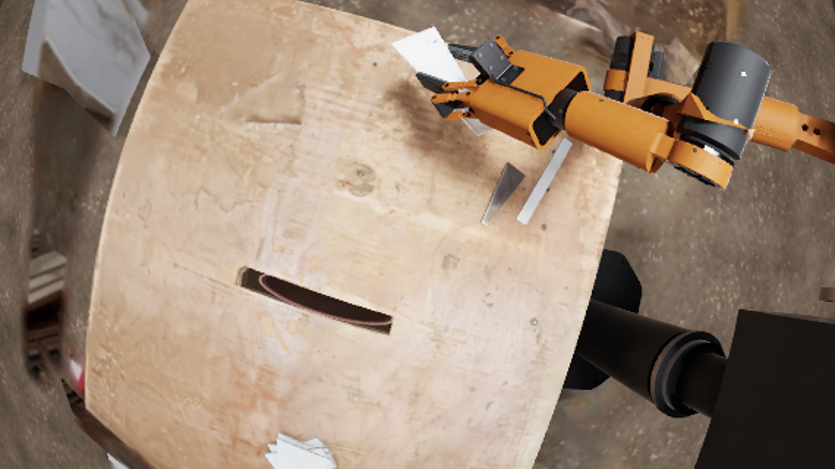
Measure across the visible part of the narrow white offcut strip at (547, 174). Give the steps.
Real size ~ 18.6 cm
Edge pixels: (520, 222), (568, 140)
Size in pixels = sqrt((568 - 520)**2 + (222 - 140)**2) = 95 px
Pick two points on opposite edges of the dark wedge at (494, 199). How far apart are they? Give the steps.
Real size ~ 11.9 cm
Edge pixels: (480, 222), (516, 168)
Size in pixels = sqrt((516 - 480)**2 + (222 - 168)**2) = 65 px
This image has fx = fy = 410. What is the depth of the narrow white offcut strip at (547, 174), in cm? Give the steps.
Distance = focal length * real size / size in pixels = 410 * 18.6 / 95 = 80.3 cm
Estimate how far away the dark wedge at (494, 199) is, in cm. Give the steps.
Distance = focal length * real size / size in pixels = 410 * 11.9 / 65 = 75.1 cm
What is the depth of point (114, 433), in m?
0.561
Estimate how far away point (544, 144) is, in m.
0.356
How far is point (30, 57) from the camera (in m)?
0.922
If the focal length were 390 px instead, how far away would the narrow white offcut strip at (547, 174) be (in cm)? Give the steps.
Distance = focal length * real size / size in pixels = 390 * 18.6 / 95 = 76.4 cm
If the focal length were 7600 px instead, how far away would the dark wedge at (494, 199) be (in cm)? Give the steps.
Distance = focal length * real size / size in pixels = 7600 * 11.9 / 65 = 1391.4 cm
